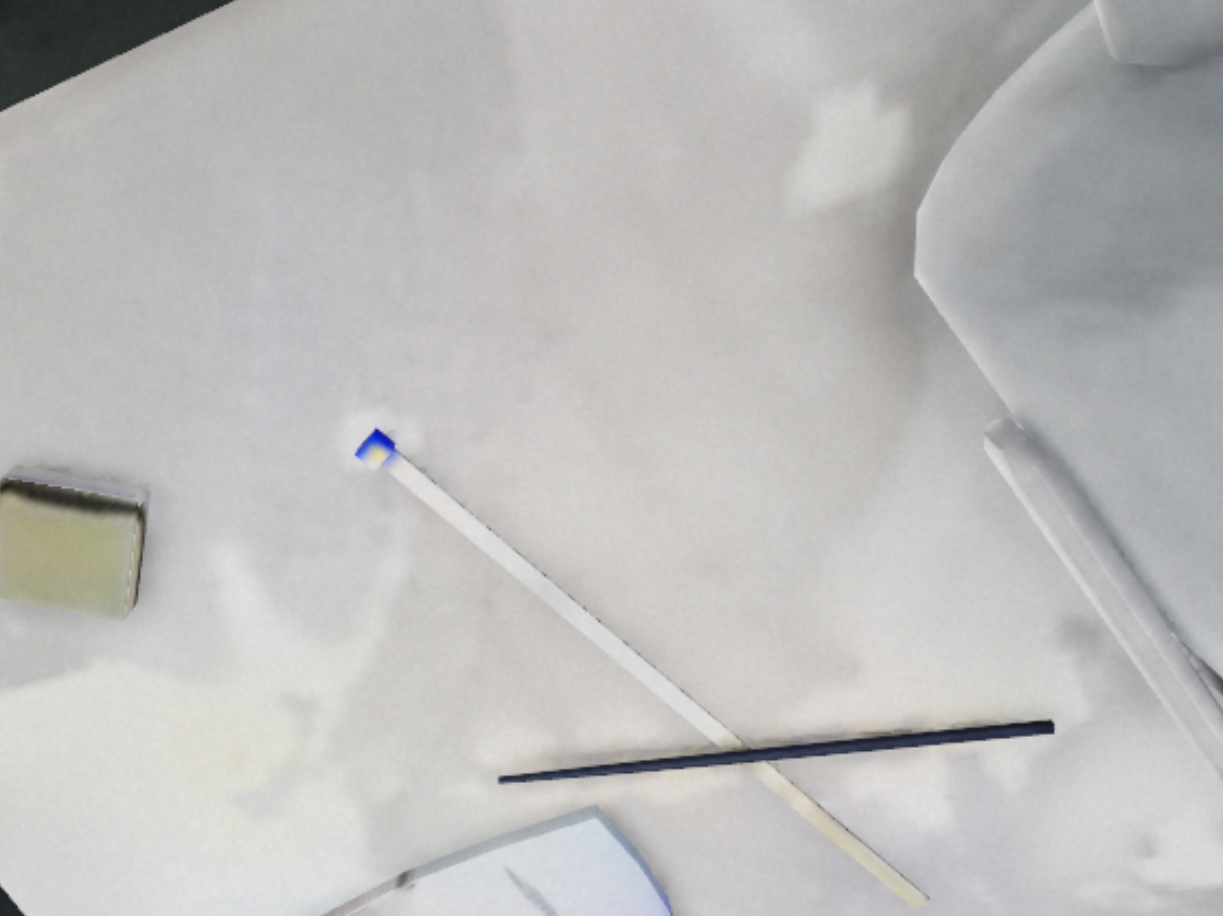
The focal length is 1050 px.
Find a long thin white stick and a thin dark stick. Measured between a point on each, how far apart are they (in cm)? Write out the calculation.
Long thin white stick: at (713, 728), depth ~ 28.0 cm
Thin dark stick: at (625, 768), depth ~ 28.2 cm
Offset in the image plane ~ 2.6 cm
Depth offset = 28.2 - 28.0 = 0.2 cm
Straight-line distance = sqrt(offset in the image plane**2 + depth offset**2) = sqrt(2.6**2 + 0.2**2) = 2.6 cm
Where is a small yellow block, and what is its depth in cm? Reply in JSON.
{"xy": [79, 542], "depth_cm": 25.3}
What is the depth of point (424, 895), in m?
0.307
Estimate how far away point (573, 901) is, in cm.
30.6
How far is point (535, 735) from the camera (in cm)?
28.6
